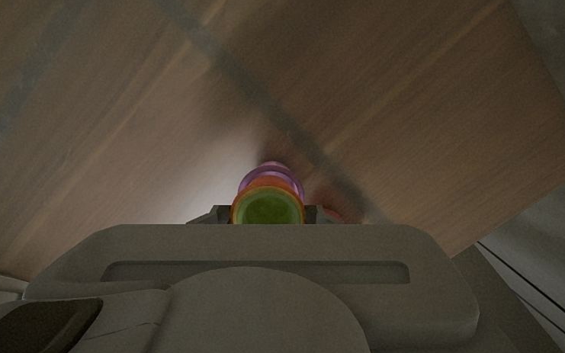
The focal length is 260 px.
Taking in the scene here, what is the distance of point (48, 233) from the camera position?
0.314 meters

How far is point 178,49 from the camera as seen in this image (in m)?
0.246

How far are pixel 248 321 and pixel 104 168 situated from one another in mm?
297

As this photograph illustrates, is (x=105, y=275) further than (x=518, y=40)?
No

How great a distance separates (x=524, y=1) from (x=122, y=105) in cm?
38.6

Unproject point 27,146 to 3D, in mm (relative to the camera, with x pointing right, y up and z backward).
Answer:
(-276, 33, -278)

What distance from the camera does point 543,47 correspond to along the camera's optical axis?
240mm

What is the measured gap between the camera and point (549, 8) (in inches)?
8.31

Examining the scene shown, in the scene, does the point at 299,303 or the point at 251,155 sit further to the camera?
the point at 251,155

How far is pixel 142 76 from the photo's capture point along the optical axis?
10.02 inches

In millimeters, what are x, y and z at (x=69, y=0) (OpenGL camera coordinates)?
(-192, 159, -233)

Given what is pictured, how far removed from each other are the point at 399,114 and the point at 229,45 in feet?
0.605

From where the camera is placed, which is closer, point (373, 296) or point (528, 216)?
point (373, 296)

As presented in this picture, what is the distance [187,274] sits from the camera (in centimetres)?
12.1

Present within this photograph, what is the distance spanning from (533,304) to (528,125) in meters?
1.517

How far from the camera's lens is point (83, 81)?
0.256 m

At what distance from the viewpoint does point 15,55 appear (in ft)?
0.813

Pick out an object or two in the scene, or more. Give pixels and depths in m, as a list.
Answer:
- orange stacking cup (280, 181): 0.218 m
